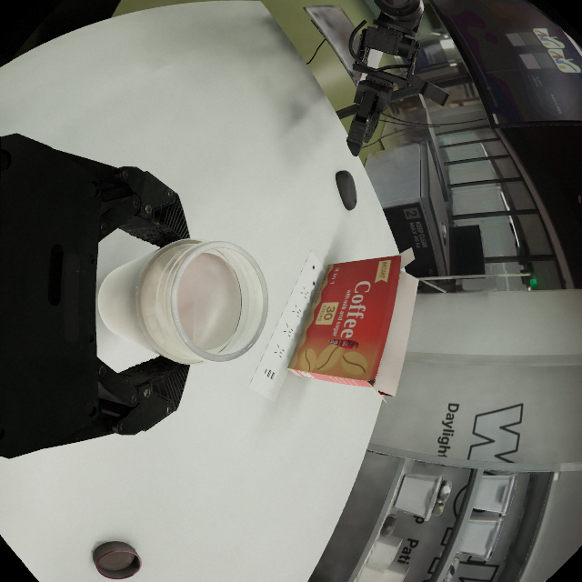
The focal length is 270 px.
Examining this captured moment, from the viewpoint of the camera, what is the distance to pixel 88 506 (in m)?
0.173

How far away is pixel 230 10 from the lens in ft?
1.109

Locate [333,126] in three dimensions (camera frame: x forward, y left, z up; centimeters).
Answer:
(63.8, -11.8, 45.6)

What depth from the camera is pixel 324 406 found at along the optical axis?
55.6cm

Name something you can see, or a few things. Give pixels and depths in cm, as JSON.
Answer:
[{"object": "black computer mouse", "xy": [344, 183], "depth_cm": 61.4}, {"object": "red coffee carton", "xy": [353, 308], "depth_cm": 45.7}, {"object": "whitish cylindrical container", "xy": [198, 323], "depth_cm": 14.5}]

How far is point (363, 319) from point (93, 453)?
0.432 metres

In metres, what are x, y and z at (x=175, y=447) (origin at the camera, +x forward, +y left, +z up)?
(0.283, 0.150, -0.204)

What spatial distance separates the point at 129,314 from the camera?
12.5 centimetres

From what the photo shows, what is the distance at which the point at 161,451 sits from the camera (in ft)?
0.873

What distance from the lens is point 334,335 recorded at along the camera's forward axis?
1.461 feet

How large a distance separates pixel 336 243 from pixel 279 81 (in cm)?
40.5

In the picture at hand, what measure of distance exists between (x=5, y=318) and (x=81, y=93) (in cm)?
33.6

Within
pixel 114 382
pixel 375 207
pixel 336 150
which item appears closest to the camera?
pixel 114 382

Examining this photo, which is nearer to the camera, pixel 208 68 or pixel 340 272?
pixel 208 68

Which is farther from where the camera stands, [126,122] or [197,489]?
[197,489]

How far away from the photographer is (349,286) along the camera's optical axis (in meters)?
0.494

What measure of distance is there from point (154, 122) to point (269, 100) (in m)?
0.273

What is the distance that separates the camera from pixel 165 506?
9.90 inches
